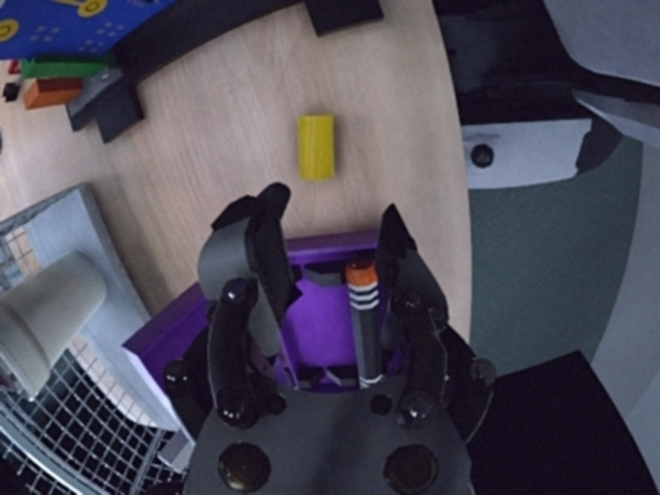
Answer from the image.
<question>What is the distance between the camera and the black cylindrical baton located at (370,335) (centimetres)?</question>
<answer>roughly 22.4 centimetres</answer>
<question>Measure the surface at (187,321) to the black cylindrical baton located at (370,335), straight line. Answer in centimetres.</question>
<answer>roughly 13.7 centimetres</answer>
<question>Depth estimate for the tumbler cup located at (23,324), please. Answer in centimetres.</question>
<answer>roughly 13.3 centimetres</answer>
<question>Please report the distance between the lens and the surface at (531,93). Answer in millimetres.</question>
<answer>roughly 548 millimetres</answer>
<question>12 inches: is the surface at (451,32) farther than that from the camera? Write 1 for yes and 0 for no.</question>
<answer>1</answer>
